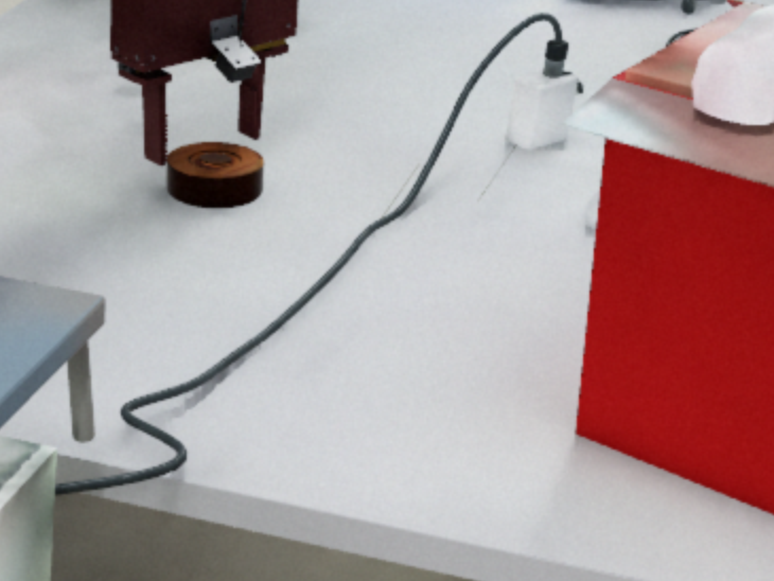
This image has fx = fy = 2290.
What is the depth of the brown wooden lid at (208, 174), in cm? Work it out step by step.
Actual span ≈ 7.9 cm
Edge pixels: (165, 174), (262, 174)
Apparent span = 262 - 165 = 97 px
Distance from the camera = focal length · actual span / apparent span = 2290 · 7.9 / 97 = 186.5 cm
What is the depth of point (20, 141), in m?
1.98
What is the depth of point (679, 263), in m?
1.42
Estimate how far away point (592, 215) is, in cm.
181.5
